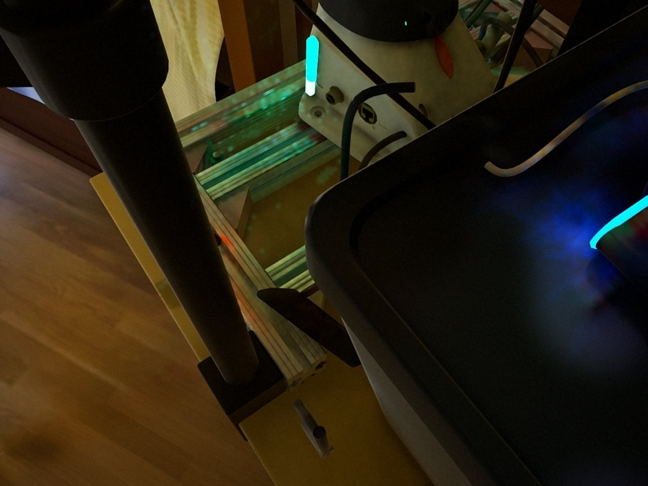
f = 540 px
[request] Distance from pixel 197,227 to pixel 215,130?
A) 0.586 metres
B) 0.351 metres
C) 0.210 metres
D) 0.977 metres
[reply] B
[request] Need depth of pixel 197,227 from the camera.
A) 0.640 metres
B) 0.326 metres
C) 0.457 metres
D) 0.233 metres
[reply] D
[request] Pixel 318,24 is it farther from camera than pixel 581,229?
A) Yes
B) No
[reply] A
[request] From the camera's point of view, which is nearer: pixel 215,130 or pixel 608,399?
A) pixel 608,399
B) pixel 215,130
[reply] A
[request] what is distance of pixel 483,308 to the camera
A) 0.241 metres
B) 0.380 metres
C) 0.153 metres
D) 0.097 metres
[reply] A
